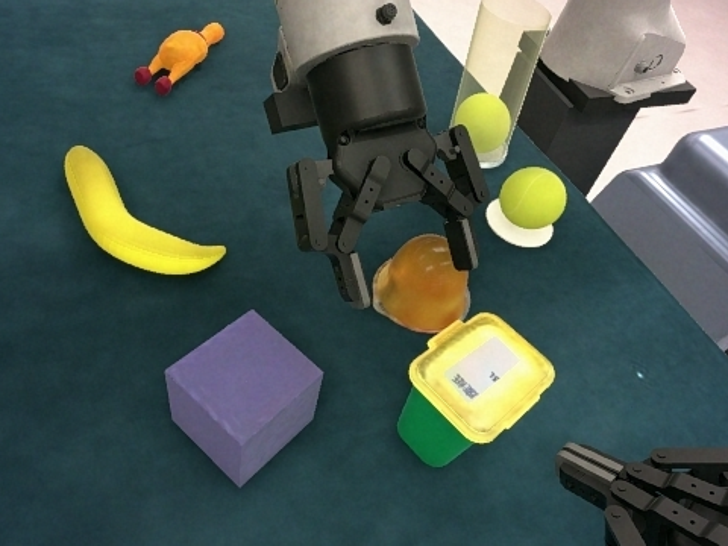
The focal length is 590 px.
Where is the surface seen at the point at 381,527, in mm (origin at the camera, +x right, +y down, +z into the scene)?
(12, 169, 390)

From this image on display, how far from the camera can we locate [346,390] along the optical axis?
45.2cm

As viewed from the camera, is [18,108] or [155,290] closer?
[155,290]

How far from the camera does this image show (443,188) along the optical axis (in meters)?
0.411

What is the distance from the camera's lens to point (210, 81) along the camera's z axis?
683 millimetres

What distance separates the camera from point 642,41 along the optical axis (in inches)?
29.15

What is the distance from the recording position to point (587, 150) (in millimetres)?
884

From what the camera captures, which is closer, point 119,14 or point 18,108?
point 18,108

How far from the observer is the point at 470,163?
429mm

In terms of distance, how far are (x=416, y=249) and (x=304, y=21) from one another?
19.9 cm

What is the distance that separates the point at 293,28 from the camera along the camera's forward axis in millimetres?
375

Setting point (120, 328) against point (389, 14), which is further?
point (120, 328)

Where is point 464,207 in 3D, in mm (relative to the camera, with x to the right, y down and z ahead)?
(73, -48, 424)

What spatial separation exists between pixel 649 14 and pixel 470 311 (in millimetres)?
493

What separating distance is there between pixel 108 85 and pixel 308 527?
0.512m

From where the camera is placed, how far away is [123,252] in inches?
18.61

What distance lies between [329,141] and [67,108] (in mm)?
365
